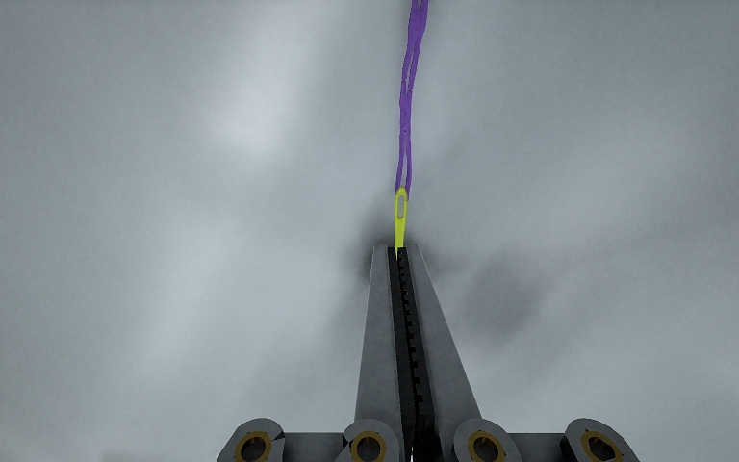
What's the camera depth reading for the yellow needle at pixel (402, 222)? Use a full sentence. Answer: In camera coordinates, the yellow needle at pixel (402, 222) has a depth of 118 millimetres.
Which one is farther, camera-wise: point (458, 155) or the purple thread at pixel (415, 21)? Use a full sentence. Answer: When point (458, 155) and the purple thread at pixel (415, 21) are compared by camera distance, the farther is point (458, 155).
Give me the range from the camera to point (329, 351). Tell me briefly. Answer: Measured from the camera, point (329, 351) is 155 millimetres away.
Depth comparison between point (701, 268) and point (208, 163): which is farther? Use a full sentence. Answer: Comparing how far point (701, 268) and point (208, 163) are from the camera, the farther is point (701, 268).
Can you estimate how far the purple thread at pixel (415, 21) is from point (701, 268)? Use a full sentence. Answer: The Euclidean distance from point (701, 268) to the purple thread at pixel (415, 21) measures 144 millimetres.
